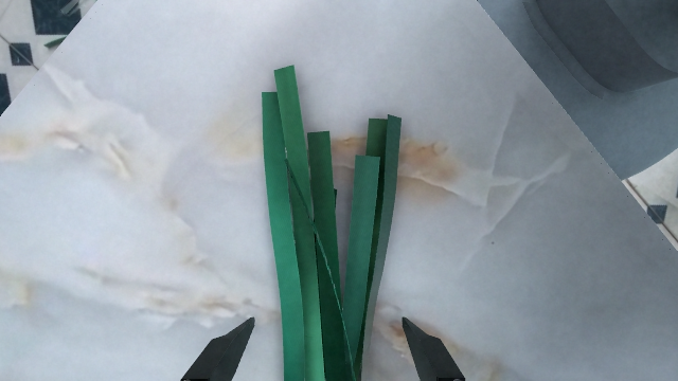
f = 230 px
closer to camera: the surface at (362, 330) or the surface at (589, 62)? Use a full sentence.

Depth-wise, of the surface at (362, 330) and the surface at (589, 62), the nearer is the surface at (362, 330).

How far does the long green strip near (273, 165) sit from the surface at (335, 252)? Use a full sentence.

The segment joining the surface at (335, 252) and the long green strip near (273, 165) has a length of 77 millimetres.

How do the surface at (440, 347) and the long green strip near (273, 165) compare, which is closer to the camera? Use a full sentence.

Of the long green strip near (273, 165) and the surface at (440, 347), the one nearer the lens is the surface at (440, 347).

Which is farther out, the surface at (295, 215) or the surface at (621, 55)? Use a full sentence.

Looking at the surface at (295, 215) and the surface at (621, 55), the one further back is the surface at (621, 55).

